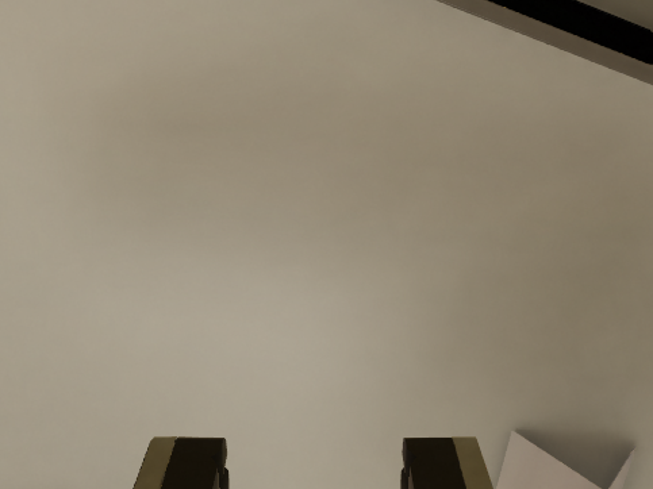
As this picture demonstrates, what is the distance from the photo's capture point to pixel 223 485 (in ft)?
0.445

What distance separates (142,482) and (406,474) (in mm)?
51

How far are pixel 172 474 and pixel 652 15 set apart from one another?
0.837ft

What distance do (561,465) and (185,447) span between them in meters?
0.222

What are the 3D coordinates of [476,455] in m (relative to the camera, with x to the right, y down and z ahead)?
(0.029, 0.041, 0.128)

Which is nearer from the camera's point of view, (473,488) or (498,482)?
(473,488)

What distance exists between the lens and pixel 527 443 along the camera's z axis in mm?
313

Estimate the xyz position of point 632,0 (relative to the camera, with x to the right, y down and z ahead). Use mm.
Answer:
(122, -98, 268)

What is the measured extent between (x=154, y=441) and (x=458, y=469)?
5.9cm

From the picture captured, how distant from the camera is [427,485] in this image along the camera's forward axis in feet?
0.398

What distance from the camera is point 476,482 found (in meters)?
0.122

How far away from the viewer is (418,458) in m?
0.128

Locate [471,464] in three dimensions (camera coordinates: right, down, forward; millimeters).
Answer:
(27, 41, 126)

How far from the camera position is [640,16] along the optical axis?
0.270m

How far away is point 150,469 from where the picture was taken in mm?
125

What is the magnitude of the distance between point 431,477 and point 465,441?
0.043 feet

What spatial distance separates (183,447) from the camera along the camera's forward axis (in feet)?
0.428

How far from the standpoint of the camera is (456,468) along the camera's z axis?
125mm

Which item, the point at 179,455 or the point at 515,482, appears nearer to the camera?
the point at 179,455

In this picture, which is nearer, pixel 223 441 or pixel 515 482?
pixel 223 441
